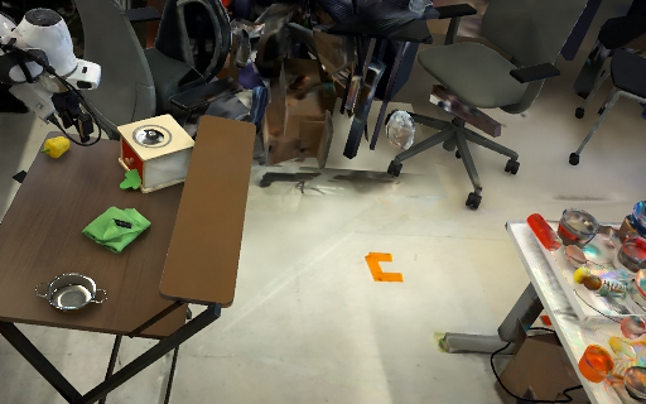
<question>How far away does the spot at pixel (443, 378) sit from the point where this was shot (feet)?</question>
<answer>Approx. 7.7 ft</answer>
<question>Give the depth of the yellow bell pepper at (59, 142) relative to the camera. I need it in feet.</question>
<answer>Approx. 5.7 ft</answer>
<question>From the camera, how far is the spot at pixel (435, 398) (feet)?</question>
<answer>Approx. 7.4 ft</answer>
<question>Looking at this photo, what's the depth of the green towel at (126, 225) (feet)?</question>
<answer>Approx. 5.2 ft</answer>
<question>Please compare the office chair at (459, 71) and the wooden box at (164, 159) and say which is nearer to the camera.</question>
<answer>The wooden box</answer>
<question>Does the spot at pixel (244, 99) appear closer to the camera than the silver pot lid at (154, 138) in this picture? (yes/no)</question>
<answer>No</answer>
